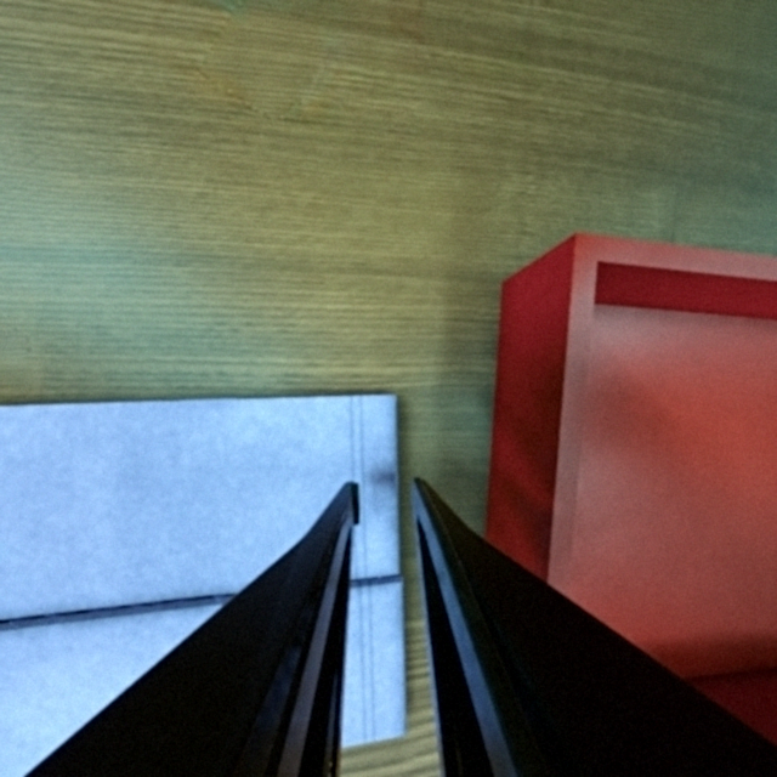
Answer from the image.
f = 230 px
<question>how much to move the arm left or right and up or down so it lines up with pixel (x=74, y=327)</question>
<answer>Left by 12.3 cm, up by 5.9 cm</answer>
<question>Follow the gripper's pointing line: does it get within 4.4 cm of pixel (x=339, y=255)?</question>
<answer>No</answer>
<question>How deep is pixel (x=339, y=255) relative to the fingertips, in the gripper's pointing direction?</question>
<answer>Around 4.6 cm</answer>
<question>In the photo, does pixel (x=736, y=578) appear to the left of the hand?</question>
<answer>No</answer>
<question>In the end effector frame, what up/down move lines me up with pixel (x=736, y=578)?</question>
<answer>Down by 7.6 cm</answer>
<question>the depth at pixel (x=74, y=327)?</question>
<answer>Around 9.3 cm</answer>
